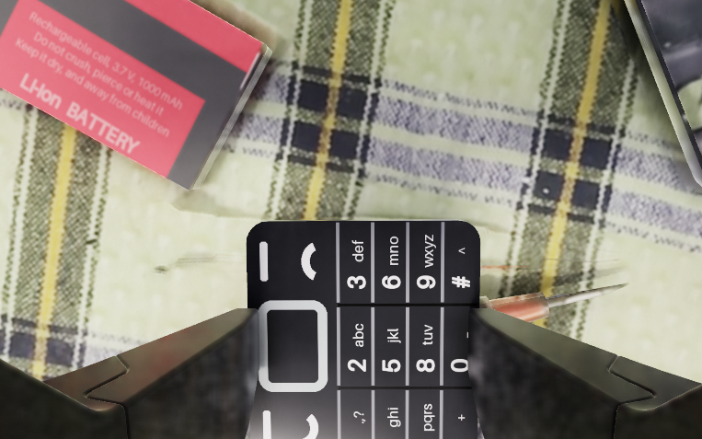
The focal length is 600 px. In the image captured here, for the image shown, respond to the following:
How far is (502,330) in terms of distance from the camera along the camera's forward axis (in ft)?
0.291

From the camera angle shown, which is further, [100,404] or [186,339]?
[186,339]

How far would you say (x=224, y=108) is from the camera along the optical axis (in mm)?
155

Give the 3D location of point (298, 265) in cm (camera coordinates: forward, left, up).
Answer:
(10.7, 0.9, -0.8)

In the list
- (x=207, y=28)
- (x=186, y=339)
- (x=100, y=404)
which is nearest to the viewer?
(x=100, y=404)

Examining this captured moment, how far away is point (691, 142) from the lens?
0.149m

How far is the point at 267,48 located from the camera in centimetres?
15.3

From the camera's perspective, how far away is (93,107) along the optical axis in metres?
0.154

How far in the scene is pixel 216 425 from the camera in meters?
0.083

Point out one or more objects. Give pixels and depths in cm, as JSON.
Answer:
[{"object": "screwdriver", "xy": [528, 304], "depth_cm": 15.8}, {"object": "black keypad", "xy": [338, 326], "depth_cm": 10.8}]

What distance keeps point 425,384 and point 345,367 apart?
0.015 metres

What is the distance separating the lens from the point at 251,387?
10.0cm

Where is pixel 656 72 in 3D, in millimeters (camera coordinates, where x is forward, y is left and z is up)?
(152, -78, 38)

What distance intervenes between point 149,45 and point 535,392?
0.126 meters

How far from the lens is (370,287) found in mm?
107

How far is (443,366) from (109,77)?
110 millimetres

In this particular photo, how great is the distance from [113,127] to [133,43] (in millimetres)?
22

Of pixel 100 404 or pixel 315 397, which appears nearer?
pixel 100 404
